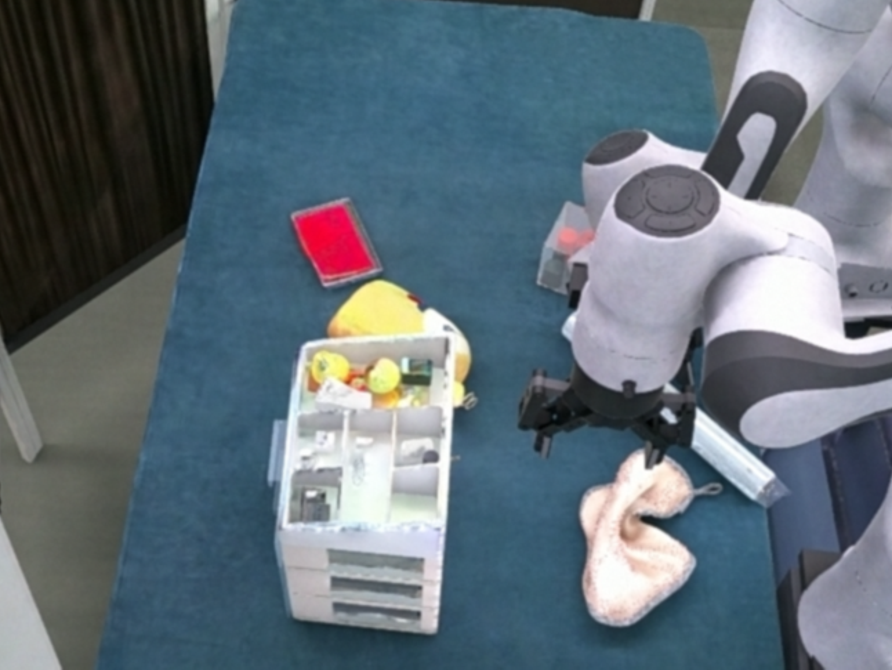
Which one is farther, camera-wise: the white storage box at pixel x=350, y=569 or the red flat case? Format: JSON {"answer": "red flat case"}
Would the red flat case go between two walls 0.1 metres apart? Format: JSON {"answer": true}
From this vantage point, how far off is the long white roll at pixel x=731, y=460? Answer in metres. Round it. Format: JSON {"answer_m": 1.5}
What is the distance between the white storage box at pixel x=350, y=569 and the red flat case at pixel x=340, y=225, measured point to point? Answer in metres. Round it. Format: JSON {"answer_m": 0.5}
